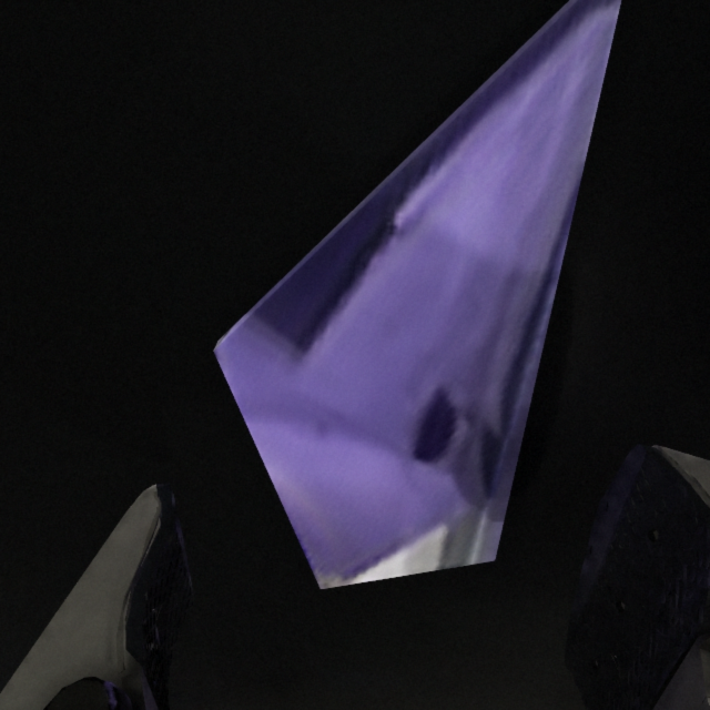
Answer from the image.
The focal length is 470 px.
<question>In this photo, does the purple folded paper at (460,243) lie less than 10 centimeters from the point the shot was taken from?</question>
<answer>yes</answer>
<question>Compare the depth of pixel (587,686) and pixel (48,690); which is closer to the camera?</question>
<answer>pixel (48,690)</answer>
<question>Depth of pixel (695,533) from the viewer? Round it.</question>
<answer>6 centimeters</answer>
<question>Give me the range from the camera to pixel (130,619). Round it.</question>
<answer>7 centimeters</answer>
